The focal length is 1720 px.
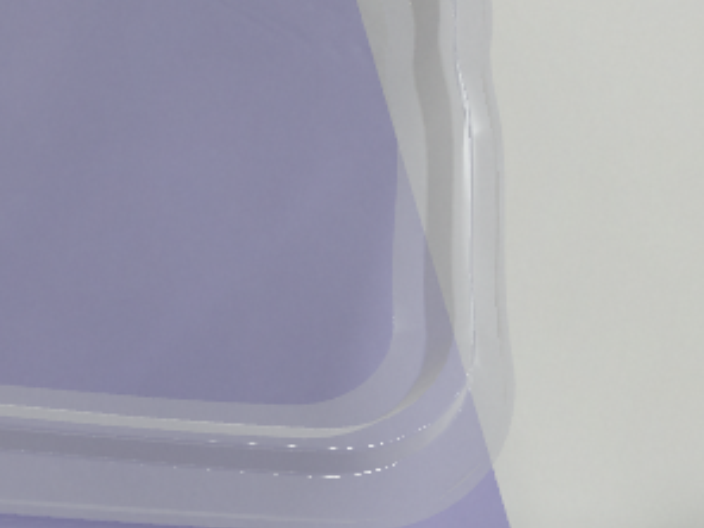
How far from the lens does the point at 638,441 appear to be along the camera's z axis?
29.2 centimetres

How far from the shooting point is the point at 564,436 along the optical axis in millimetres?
289

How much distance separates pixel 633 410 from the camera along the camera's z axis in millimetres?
294

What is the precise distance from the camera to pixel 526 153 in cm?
31.0

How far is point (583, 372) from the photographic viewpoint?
295mm

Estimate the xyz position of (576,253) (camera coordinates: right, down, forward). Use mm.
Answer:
(40, -2, 304)

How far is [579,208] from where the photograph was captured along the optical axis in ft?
1.010

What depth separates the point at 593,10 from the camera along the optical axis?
1.071ft

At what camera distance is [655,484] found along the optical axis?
11.41 inches

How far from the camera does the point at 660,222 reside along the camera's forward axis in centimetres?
31.1
